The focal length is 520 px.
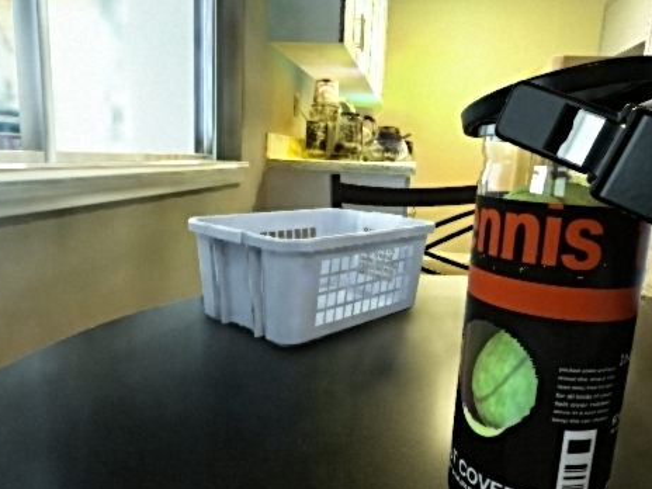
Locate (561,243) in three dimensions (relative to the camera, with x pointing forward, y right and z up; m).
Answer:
(0.194, 0.089, 0.000)

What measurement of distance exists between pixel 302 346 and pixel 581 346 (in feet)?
1.245

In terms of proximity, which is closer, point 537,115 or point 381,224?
point 537,115

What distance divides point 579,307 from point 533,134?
6.9cm

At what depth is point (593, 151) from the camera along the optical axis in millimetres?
159

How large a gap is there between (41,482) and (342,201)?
1.046 m

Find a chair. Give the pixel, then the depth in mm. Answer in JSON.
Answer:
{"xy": [460, 196], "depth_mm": 1425}

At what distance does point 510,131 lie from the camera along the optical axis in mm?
188

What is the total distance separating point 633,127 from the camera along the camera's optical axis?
0.140 metres

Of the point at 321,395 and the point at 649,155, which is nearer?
the point at 649,155

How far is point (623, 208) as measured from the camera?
14.3 cm

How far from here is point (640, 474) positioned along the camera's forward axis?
0.342m

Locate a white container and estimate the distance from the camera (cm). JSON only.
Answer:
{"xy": [260, 277], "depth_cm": 55.1}

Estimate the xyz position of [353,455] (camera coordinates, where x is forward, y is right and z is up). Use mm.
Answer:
(352, 19, -146)

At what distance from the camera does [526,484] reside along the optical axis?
21.2 centimetres

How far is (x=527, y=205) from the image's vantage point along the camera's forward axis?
0.199 metres

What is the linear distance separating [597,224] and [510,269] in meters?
0.036

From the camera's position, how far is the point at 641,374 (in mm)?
511

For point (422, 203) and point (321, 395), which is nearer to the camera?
point (321, 395)
